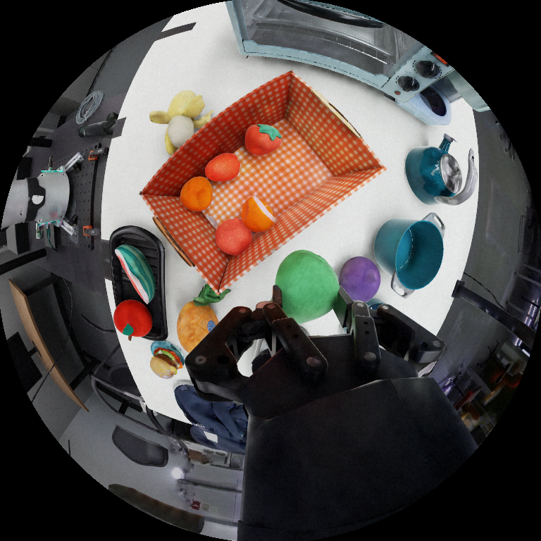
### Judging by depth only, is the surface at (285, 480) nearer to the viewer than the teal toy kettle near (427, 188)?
yep

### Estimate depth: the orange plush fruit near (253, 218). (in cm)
roughly 24.1 cm

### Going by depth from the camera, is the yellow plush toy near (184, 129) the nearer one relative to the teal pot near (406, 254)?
yep

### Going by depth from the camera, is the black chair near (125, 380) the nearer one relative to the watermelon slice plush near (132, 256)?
nope

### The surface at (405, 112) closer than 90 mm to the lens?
nope

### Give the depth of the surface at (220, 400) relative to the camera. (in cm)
roughly 7.6 cm

